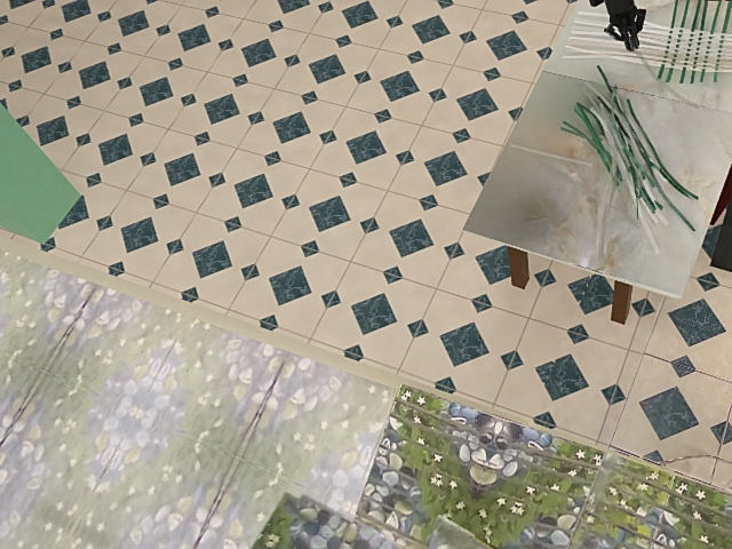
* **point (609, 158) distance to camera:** 2.33 metres
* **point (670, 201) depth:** 2.23 metres
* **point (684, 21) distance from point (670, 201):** 0.64 metres
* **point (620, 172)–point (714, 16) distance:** 0.62 metres
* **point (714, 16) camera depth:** 2.49 metres
